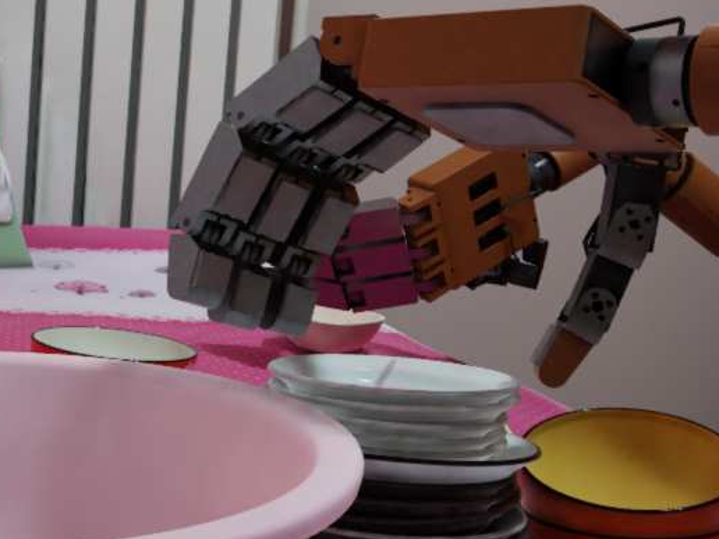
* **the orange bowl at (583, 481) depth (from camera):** 0.880 m
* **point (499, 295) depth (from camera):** 2.698 m
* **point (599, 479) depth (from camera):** 0.882 m
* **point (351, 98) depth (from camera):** 0.734 m
